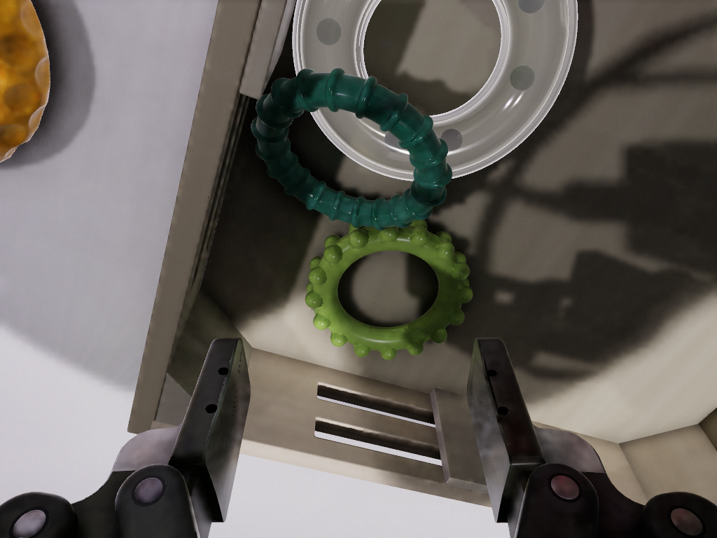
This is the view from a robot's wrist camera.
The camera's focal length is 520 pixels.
Find the difference in distance from the camera, the lime green ring at <363, 338> versus the teal green ring at <322, 94>. I need it in cm. Format: JSON -> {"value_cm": 8.1}
Is the spot at <115, 354> located more distant from the camera compared to the spot at <267, 223>? Format: JSON -> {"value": true}
Estimate depth: the spot at <305, 95>. I need it in cm. Format: JSON -> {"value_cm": 14.4}
